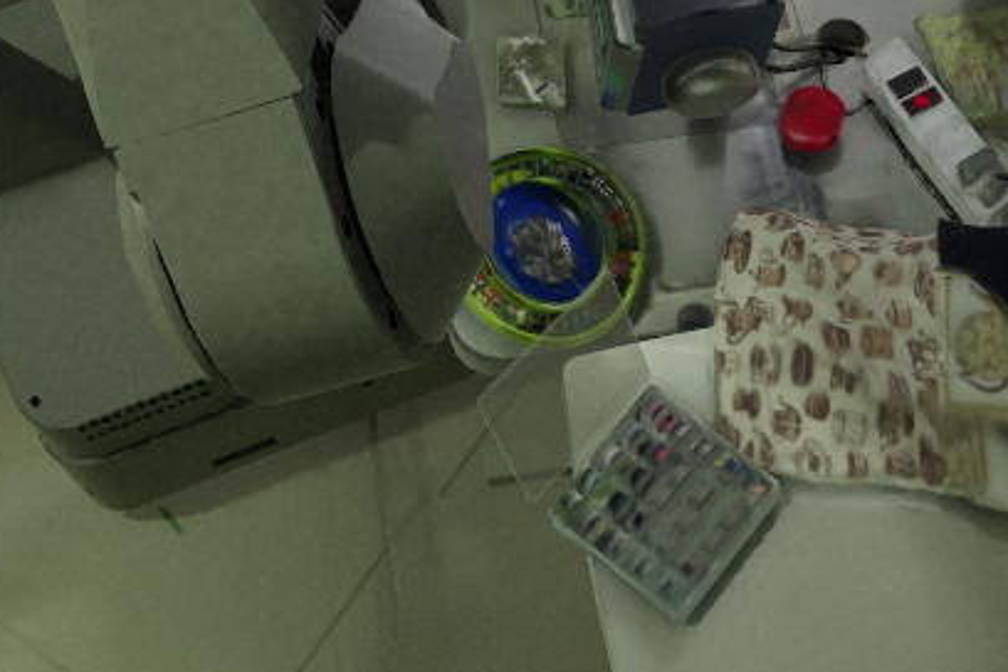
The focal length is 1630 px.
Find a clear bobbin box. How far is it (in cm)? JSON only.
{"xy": [668, 512], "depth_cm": 109.9}
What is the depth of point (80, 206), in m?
1.56
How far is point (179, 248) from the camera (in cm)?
49.1
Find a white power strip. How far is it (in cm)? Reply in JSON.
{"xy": [954, 144], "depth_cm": 125.7}
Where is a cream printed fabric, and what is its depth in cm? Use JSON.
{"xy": [964, 401], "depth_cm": 111.2}
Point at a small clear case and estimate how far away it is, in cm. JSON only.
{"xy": [532, 55], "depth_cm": 129.7}
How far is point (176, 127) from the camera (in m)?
0.48
